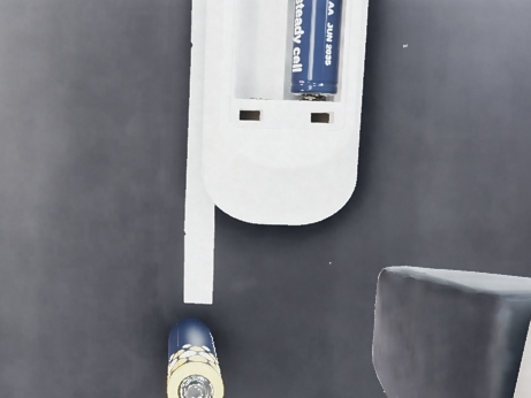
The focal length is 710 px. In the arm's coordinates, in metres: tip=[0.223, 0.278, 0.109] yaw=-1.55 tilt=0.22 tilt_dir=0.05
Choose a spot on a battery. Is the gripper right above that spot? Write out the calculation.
Battery: pixel (198, 357)
Going straight down, the gripper lands at: (175, 201)
Offset right in the picture: about 0.005 m
Offset up in the picture: about -0.037 m
Picture right, in the arm's axes = (cos(yaw), sin(yaw)) = (cos(-1.55), sin(-1.55)) = (0.021, -1.000)
Picture up, in the arm's axes = (-sin(yaw), cos(yaw)) = (1.000, 0.021)
Move = offset right * picture right + offset up * picture up = 0.005 * (0.021, -1.000) + (-0.037) * (1.000, 0.021) = (-0.037, -0.006) m
New position = tip + move = (0.223, 0.278) + (-0.037, -0.006) = (0.186, 0.272) m
Distance to move = sqrt((-0.037)^2 + (-0.006)^2) = 0.037 m
Lined up (within 0.02 m)? 0.037 >= 0.02, so no
